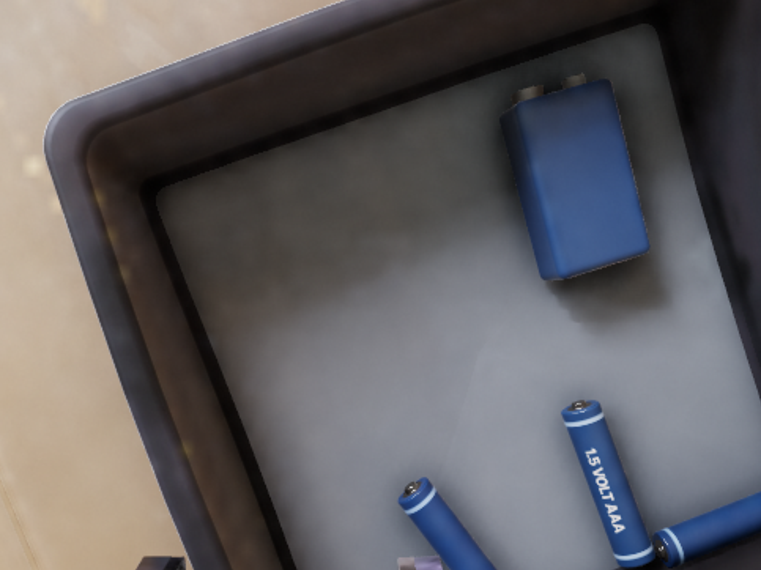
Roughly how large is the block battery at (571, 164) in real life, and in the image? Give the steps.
Physical size ≈ 4.5 cm
Edge pixels: (553, 91), (597, 269)
Size in pixels = √((597 − 553)² + (269 − 91)²) = 183 px
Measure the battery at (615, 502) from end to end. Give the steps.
Physical size ≈ 4.7 cm
Edge pixels: (577, 401), (639, 566)
Size in pixels = √((639 − 577)² + (566 − 401)²) = 176 px
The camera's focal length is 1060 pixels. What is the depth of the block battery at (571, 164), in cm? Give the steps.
Depth = focal length × physical size / size in pixels = 1060 × 4.5 / 183 = 26.1 cm
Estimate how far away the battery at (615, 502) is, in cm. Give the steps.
Depth = focal length × physical size / size in pixels = 1060 × 4.7 / 176 = 28.3 cm
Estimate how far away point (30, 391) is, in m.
0.270
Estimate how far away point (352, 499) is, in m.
0.281
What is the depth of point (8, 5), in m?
0.260
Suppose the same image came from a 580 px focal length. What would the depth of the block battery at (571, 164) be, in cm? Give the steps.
Depth = focal length × physical size / size in pixels = 580 × 4.5 / 183 = 14.3 cm
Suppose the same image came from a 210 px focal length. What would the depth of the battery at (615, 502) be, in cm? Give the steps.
Depth = focal length × physical size / size in pixels = 210 × 4.7 / 176 = 5.6 cm
